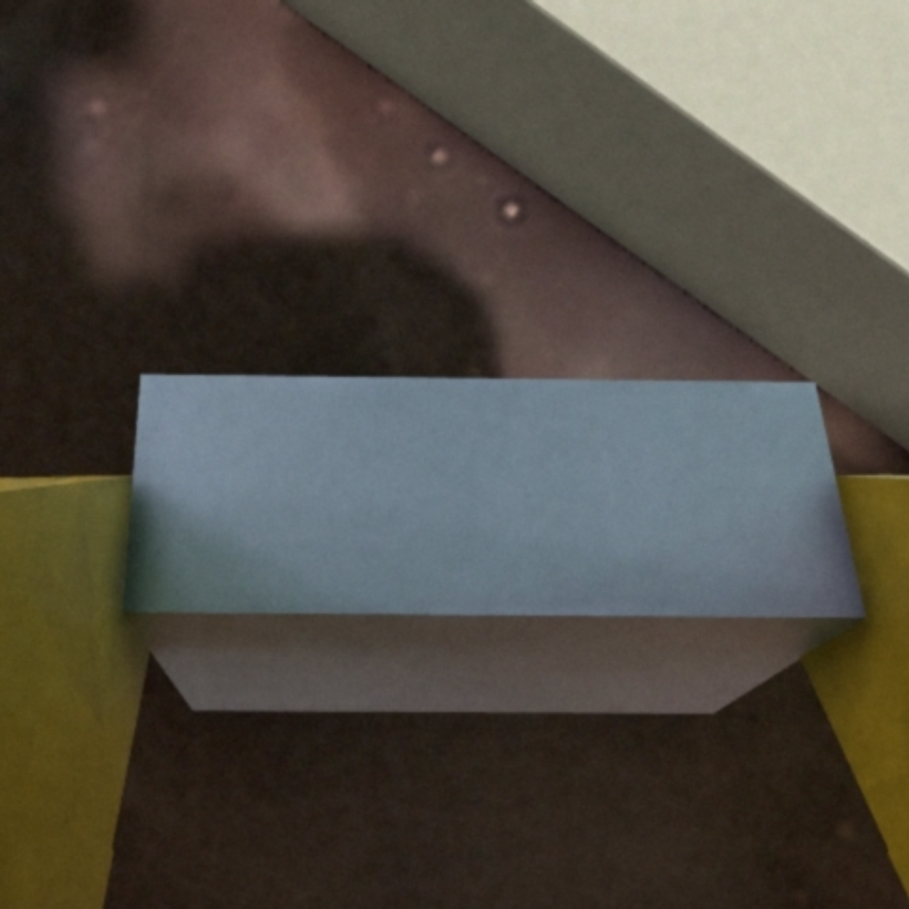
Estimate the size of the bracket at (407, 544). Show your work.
Physical span ≈ 5.5 cm
Endpoints: (128, 541), (849, 550)
Apparent span = √((849 - 128)² + (550 - 541)²) = 721 px
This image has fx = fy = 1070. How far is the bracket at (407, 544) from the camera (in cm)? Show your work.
Distance = focal length · physical span / apparent span = 1070 · 5.5 / 721 = 8.2 cm
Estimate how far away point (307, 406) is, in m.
0.09
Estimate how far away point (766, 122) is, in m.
0.13
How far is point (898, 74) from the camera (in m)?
0.13
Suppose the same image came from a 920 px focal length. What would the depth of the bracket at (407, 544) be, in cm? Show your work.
Distance = focal length · physical span / apparent span = 920 · 5.5 / 721 = 7.0 cm
